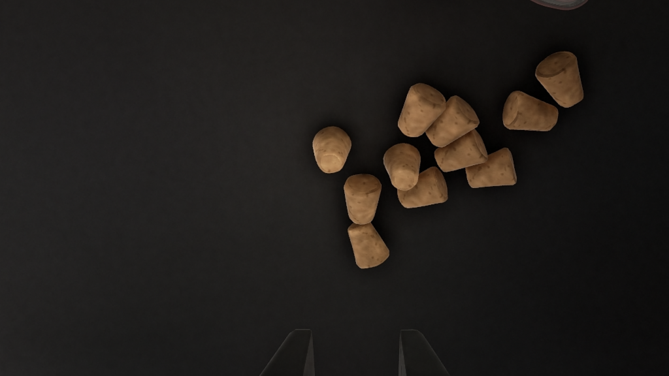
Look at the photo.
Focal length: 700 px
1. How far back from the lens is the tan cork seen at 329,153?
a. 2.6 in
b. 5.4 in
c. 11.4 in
b
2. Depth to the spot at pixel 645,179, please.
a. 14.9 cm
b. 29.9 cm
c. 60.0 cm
a
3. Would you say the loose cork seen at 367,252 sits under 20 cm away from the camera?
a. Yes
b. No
a
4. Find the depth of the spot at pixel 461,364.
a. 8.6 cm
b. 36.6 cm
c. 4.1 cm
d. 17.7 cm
d
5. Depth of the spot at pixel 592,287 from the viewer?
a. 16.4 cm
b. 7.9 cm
a
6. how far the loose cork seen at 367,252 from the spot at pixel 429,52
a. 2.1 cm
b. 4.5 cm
b
